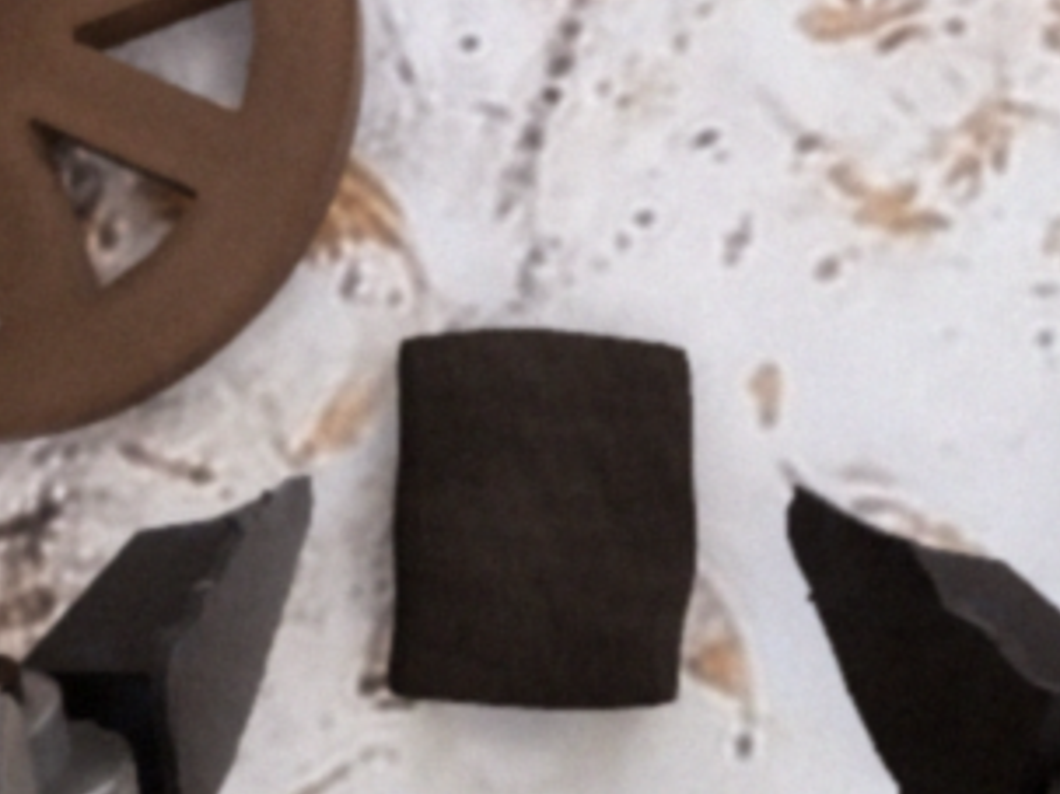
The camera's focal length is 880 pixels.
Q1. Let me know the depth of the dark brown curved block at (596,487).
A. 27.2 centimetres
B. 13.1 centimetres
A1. B.

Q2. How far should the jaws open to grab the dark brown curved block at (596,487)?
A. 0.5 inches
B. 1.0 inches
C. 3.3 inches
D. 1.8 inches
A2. D.

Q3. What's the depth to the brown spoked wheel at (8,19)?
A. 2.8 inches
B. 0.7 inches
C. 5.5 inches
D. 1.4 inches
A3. C.

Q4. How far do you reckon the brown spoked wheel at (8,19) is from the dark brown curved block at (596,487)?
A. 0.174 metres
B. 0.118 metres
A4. B.

